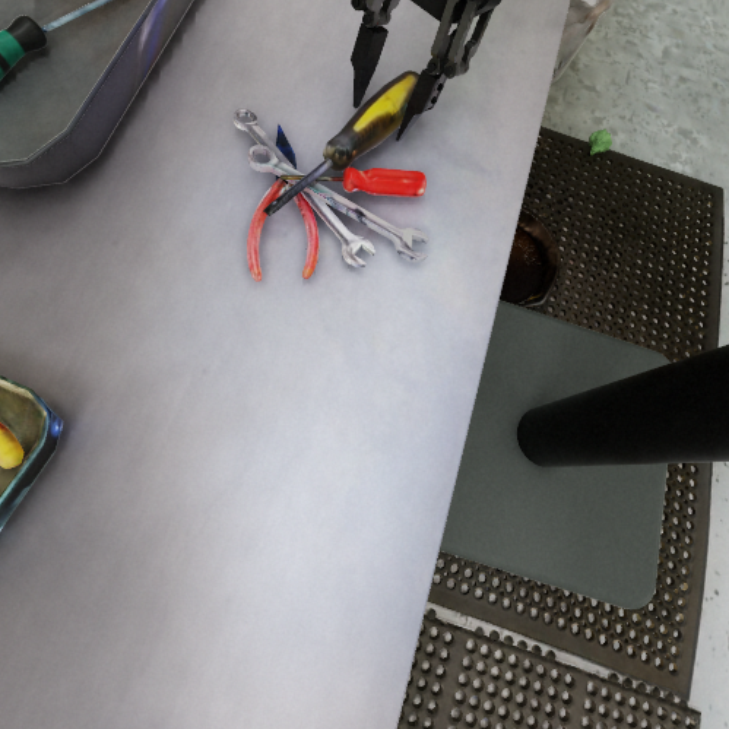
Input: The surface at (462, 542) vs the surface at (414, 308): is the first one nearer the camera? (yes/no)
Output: no
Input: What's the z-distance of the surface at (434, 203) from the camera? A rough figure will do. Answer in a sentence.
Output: The distance between the camera and the surface at (434, 203) comes out to 0.37 m.
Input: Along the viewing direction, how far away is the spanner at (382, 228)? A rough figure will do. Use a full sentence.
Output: From the look of it, the spanner at (382, 228) is 0.34 m from the camera.
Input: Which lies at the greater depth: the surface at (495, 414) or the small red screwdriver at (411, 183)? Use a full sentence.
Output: Comparing the small red screwdriver at (411, 183) and the surface at (495, 414), the more distant object is the surface at (495, 414).
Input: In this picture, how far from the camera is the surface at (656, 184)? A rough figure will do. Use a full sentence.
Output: The photo places the surface at (656, 184) at a depth of 1.45 m.
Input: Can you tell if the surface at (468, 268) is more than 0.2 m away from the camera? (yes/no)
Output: yes
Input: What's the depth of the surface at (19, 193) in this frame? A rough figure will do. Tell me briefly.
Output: The depth of the surface at (19, 193) is 0.34 m.
